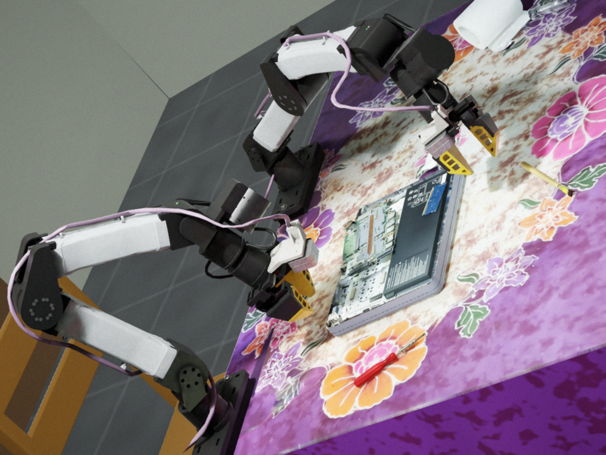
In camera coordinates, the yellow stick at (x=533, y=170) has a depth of 2.3 metres.
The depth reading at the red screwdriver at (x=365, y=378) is 2.2 metres.
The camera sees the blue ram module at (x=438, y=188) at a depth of 2.4 metres.
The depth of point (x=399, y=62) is 2.3 metres.
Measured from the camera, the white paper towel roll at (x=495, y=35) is 2.7 metres away.
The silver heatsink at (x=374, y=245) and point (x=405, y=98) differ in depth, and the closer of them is the silver heatsink at (x=374, y=245).
